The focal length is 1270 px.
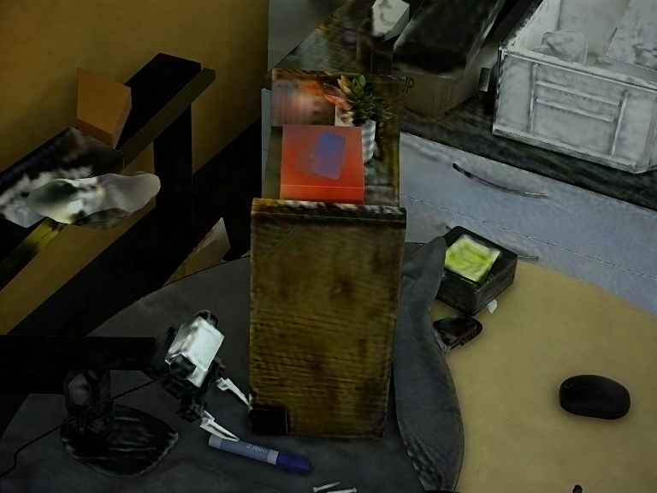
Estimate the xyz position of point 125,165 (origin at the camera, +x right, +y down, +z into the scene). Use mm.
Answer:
(-382, -152, 2386)

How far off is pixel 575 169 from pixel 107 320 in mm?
1040

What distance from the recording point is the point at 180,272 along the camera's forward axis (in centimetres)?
259.7

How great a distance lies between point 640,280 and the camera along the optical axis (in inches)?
97.53

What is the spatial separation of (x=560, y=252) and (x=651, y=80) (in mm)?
390

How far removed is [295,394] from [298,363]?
0.054 meters

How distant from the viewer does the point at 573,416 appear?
1.672m

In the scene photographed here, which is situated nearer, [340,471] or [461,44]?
[340,471]

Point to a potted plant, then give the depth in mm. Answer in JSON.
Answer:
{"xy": [357, 108], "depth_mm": 1603}

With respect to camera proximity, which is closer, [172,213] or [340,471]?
[340,471]

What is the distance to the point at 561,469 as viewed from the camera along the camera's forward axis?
5.242 ft

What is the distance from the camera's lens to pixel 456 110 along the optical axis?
8.403ft

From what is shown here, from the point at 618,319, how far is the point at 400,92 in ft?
1.573

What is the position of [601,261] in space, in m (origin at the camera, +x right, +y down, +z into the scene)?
(0.537, 0.029, 2.496)

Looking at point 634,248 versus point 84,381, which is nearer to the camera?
point 84,381

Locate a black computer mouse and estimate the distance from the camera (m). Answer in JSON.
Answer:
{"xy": [591, 389], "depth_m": 1.667}

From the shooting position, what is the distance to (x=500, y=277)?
72.09 inches

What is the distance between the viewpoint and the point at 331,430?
1.615 meters

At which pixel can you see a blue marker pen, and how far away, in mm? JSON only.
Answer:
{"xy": [300, 466], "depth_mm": 1564}

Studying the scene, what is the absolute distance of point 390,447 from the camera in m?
1.610
